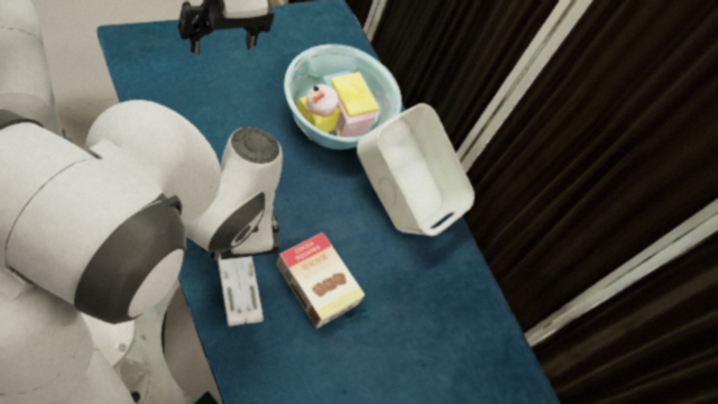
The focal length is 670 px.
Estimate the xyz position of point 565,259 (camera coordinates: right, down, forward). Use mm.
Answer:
(445, 124, 1449)

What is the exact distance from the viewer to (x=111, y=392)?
2.509 feet

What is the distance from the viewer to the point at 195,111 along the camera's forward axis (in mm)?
1433

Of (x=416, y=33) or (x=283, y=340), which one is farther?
(x=416, y=33)

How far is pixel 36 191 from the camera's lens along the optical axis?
1.668ft

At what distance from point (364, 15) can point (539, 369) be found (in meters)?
1.140

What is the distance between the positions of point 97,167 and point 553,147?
1.009 meters

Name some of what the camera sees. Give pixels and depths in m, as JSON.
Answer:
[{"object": "snack box", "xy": [312, 259], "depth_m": 1.278}, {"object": "toy cake", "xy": [320, 98], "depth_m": 1.400}, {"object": "white plastic bin", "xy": [412, 148], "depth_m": 1.445}, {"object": "long white slab", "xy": [244, 306], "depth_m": 1.161}, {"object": "yellow block", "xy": [353, 82], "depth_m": 1.477}]

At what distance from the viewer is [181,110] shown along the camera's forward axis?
1.425 m

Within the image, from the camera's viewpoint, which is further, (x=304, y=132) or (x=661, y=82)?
(x=304, y=132)

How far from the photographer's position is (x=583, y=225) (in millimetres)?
1368

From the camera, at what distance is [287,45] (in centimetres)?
159.0

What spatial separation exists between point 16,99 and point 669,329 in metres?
1.179

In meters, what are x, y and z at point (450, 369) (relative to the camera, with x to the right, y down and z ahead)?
(0.176, 0.322, 1.295)

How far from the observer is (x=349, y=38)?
165.2 cm

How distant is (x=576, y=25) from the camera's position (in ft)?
3.898

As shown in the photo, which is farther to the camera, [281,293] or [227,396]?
[281,293]

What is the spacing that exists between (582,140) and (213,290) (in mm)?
751
